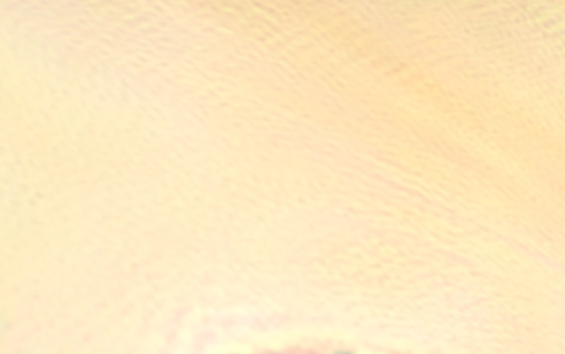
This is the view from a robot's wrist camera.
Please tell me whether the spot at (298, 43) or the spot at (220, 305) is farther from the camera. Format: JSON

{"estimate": "spot at (298, 43)"}

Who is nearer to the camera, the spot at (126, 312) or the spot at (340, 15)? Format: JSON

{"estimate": "spot at (126, 312)"}

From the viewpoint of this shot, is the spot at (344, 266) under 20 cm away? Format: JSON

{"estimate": false}

